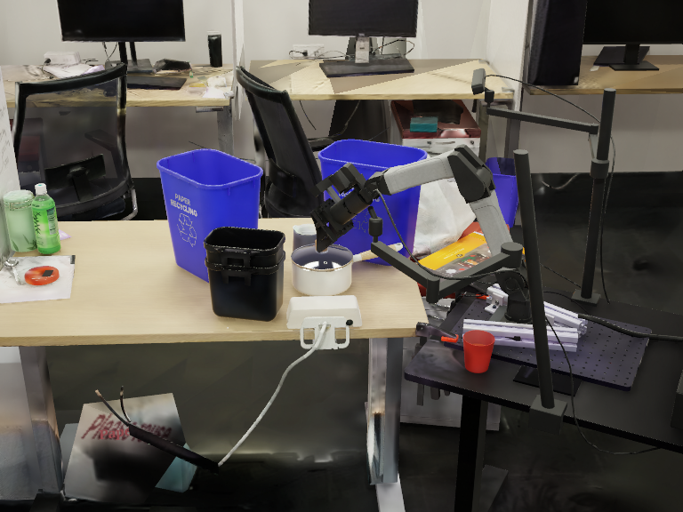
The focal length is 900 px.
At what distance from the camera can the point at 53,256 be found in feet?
8.607

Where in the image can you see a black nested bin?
[242,253]

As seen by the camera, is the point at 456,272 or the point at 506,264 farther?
the point at 456,272

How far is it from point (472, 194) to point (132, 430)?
1179 millimetres

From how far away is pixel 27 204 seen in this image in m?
2.605

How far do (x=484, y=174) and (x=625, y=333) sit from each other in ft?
1.745

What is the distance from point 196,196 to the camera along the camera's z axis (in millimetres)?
2353

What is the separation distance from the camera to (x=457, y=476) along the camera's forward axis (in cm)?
251.4

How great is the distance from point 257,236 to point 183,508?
94.4 centimetres

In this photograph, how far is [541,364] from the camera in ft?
6.286

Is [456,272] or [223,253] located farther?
[456,272]

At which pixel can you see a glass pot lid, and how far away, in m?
[336, 253], 2.426 m

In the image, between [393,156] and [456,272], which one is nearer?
[393,156]

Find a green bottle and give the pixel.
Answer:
(48, 236)

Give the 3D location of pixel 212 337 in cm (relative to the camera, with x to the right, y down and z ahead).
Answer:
(-32.1, 20.3, 223.8)

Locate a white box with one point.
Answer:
(300, 313)

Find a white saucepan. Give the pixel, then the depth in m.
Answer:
(308, 287), 2.395 m

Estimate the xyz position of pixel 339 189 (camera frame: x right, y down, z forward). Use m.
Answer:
(-0.006, -0.170, 2.295)

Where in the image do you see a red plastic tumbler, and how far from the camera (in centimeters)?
(481, 344), 214.2 centimeters

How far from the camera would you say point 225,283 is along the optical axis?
220.8 centimetres

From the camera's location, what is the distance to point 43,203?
8.451 feet

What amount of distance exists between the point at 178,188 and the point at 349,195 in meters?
0.469

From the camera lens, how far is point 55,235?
2628 mm
